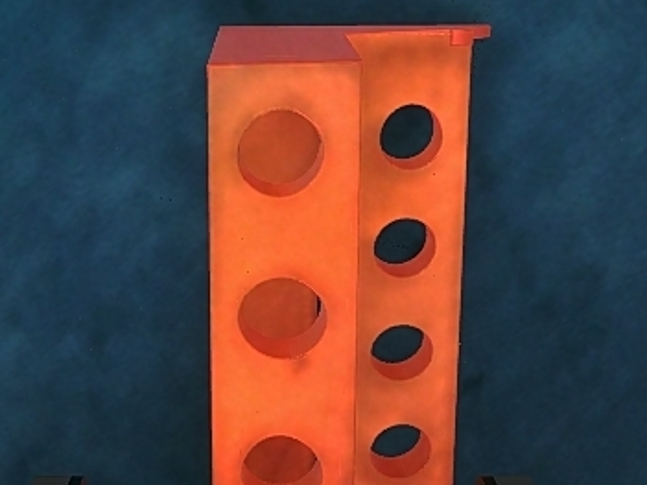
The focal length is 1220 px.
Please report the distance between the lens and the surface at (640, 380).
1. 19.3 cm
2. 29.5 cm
2
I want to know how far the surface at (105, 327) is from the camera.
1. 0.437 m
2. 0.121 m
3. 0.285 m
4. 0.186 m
3
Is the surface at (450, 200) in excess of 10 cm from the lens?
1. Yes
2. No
1
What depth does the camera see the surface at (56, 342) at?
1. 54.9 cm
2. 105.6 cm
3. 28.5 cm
3
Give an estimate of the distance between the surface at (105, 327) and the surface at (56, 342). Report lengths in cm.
1.2 cm
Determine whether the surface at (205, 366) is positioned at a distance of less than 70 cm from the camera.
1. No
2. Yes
2
